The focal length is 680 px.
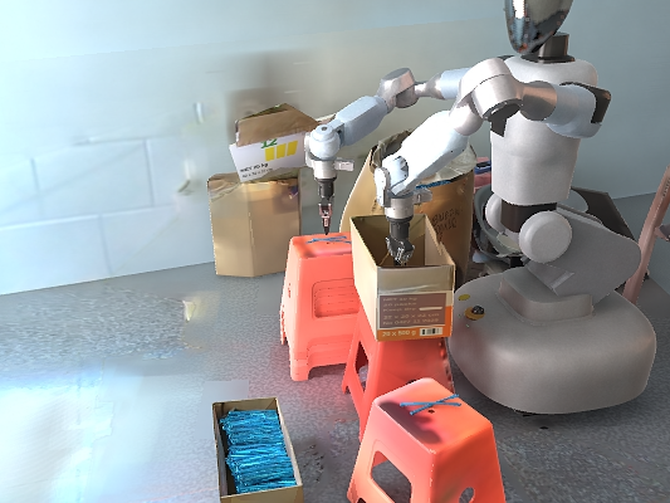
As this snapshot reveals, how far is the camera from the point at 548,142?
1767mm

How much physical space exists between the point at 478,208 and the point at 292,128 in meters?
0.813

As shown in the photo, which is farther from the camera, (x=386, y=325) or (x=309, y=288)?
(x=309, y=288)

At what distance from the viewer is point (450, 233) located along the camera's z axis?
2.450 metres

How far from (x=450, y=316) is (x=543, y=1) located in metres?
0.810

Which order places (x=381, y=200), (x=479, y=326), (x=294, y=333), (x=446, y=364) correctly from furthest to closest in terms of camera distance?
(x=294, y=333) → (x=479, y=326) → (x=446, y=364) → (x=381, y=200)

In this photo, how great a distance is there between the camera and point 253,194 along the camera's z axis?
2.773 metres

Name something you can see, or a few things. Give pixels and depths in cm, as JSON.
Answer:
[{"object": "orange stool", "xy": [455, 458], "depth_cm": 149.8}]

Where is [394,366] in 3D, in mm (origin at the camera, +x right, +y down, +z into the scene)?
(161, 314, 1866)

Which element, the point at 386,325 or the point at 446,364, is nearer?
the point at 386,325

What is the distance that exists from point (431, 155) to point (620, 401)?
981mm

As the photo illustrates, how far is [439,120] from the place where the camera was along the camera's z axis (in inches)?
59.69

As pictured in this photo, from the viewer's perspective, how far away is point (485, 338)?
1987 mm

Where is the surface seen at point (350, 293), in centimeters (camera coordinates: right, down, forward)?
(4.8, 13.5, 217.8)

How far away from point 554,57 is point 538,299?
0.677 m

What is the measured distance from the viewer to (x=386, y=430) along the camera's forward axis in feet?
5.221

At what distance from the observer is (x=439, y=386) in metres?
1.672

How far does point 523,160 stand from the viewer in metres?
1.809
